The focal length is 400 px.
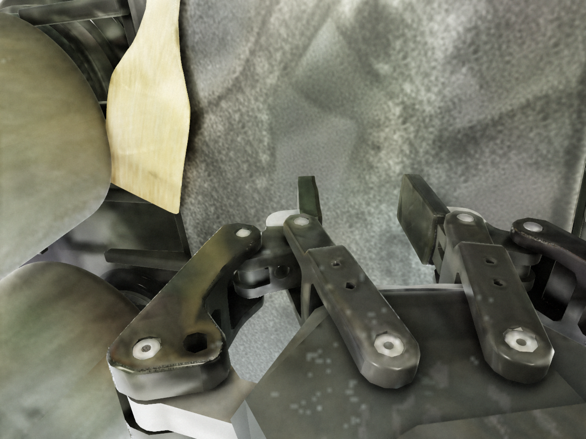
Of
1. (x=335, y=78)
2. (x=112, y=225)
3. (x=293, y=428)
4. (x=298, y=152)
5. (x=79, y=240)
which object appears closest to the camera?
(x=293, y=428)

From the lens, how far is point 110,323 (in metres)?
0.308

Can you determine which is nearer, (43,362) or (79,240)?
(43,362)

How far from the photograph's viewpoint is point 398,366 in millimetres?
72

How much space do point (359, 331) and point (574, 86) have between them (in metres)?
0.160

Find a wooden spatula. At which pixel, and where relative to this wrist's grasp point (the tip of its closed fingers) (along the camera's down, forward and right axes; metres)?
(143, 140), offset (-0.040, 0.079, -0.121)

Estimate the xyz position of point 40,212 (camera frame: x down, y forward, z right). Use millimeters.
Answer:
(-4, 222, -139)

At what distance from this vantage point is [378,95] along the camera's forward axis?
0.655 feet

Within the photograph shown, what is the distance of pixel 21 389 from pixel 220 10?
255 millimetres

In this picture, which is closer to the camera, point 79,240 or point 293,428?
point 293,428

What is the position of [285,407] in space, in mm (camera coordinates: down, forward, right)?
(34, 72, -1)

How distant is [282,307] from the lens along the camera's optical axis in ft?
0.937

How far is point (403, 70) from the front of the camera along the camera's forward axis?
191mm

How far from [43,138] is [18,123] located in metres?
0.014

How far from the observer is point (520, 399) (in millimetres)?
73

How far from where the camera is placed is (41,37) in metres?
0.238

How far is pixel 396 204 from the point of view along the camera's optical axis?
22.1 cm

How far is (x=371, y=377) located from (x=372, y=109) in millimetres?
157
